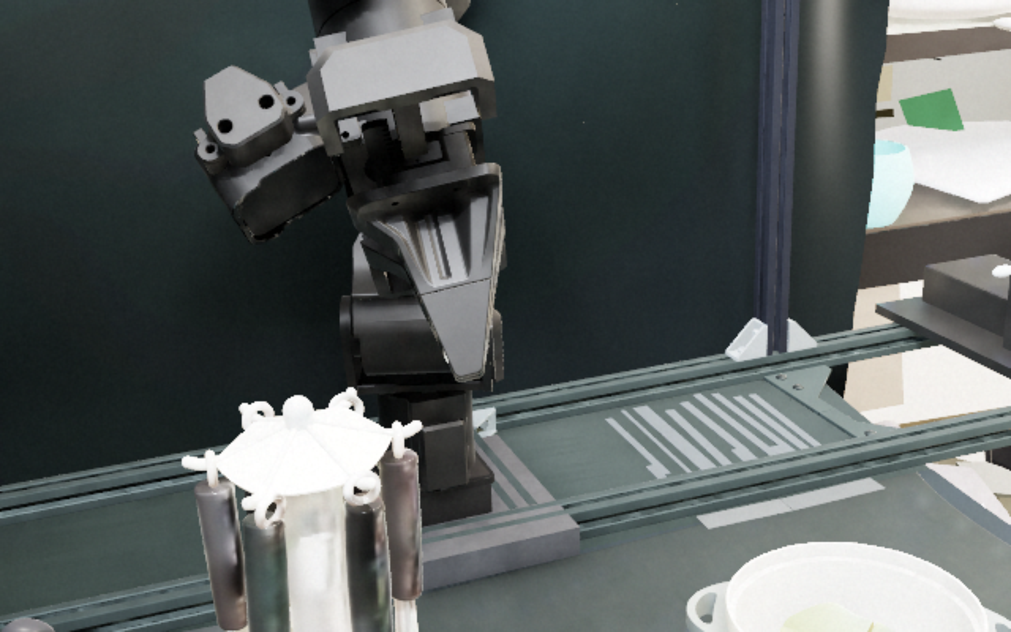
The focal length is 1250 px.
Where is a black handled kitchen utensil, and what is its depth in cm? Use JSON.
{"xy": [263, 561], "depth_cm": 41.6}
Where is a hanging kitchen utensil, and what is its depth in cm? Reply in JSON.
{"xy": [367, 609], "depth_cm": 43.2}
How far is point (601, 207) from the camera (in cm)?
93.6
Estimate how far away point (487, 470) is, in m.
0.753
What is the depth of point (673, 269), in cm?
97.9
